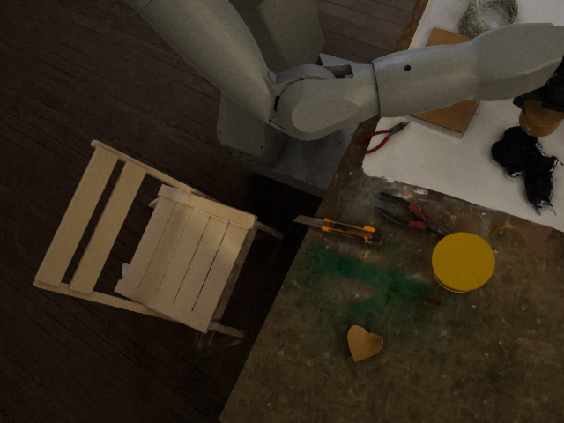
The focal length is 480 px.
* **point-to-point distance the folding chair at x=201, y=247–the black rag at x=518, y=144:** 983 mm
* **pixel x=113, y=382 depth value:** 2044 mm
* **distance from camera to pixel x=133, y=349:** 2054 mm
* **larger camera distance the black rag at x=518, y=144 or the folding chair at x=201, y=247:** the folding chair
* **camera distance pixel x=176, y=111 minus pixel x=268, y=4:** 1251 mm
